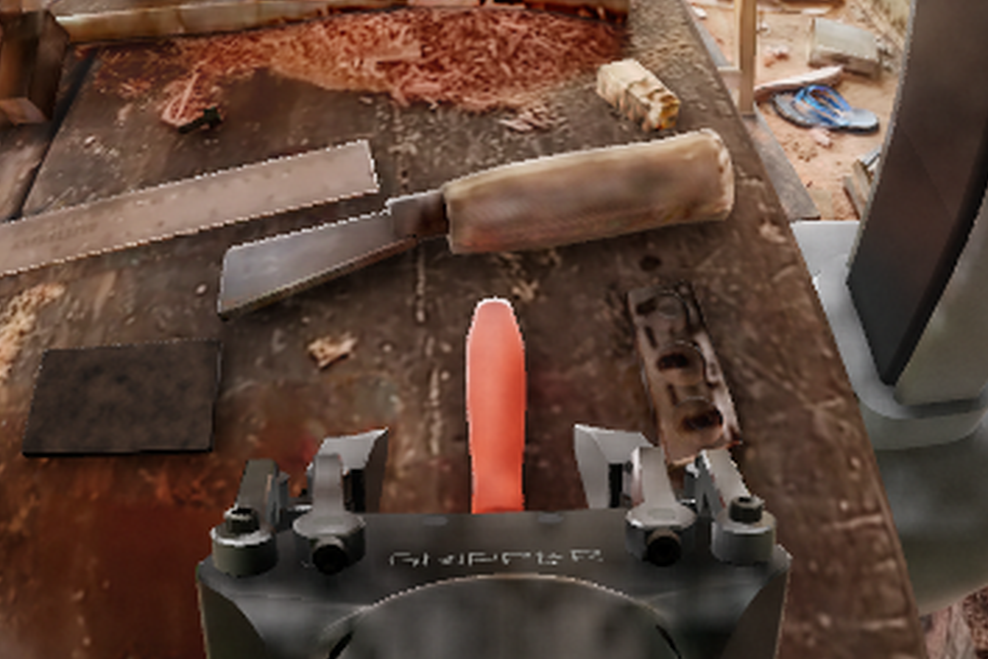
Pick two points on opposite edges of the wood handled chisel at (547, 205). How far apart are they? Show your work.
True size ≈ 22.3 cm
Edges: (223, 272), (730, 168)
Apparent size = sqrt((730 - 223)^2 + (272 - 168)^2) = 518 px
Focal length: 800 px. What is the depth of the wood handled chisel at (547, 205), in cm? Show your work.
Distance from the camera = focal length * true size / apparent size = 800 * 22.3 / 518 = 34.4 cm
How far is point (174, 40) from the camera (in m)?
0.489
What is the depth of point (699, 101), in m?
0.411
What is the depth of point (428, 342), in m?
0.319
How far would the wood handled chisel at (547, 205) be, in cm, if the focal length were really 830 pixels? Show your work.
Distance from the camera = focal length * true size / apparent size = 830 * 22.3 / 518 = 35.7 cm
